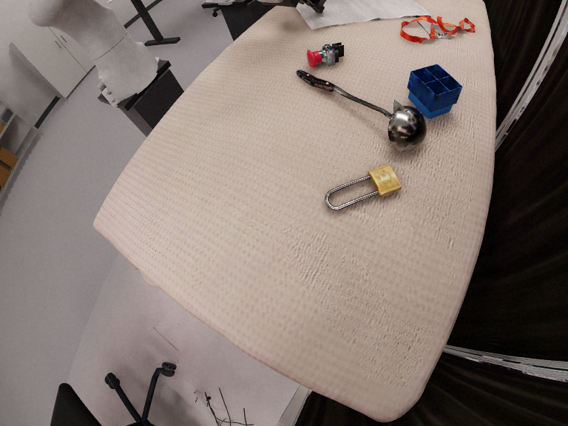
What's the depth to the spot at (x=72, y=14)?
Approximately 27.7 cm.
What's the depth to the blue box near (x=438, y=101)?
Approximately 31.8 cm.
What's the depth to the red push button switch near (x=332, y=54)?
Approximately 41.5 cm.
